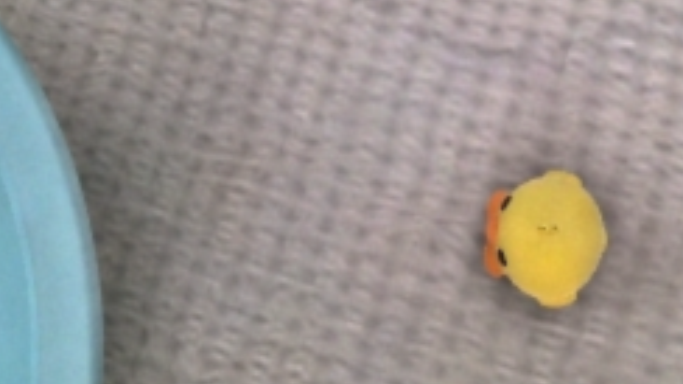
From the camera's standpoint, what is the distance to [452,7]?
0.31 meters

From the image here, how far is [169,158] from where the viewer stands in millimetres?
319

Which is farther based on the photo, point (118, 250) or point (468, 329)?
point (118, 250)

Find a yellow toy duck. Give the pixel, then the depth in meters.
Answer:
[550,231], 0.258 meters

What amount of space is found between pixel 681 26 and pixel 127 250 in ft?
0.60

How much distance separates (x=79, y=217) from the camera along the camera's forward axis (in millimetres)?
221

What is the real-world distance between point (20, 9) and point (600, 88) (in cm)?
19.1

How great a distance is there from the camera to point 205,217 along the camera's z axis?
0.31 meters

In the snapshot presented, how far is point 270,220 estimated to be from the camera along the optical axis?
0.31 m

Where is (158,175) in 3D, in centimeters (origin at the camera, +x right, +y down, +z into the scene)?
(-5.8, -0.6, 31.9)

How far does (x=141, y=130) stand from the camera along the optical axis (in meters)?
0.32

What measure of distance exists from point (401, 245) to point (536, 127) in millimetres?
54

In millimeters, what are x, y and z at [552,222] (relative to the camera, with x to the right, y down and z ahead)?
(55, 8, 261)

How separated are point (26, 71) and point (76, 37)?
10.5 cm

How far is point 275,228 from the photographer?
1.015 feet

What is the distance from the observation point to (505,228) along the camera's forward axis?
27.1cm
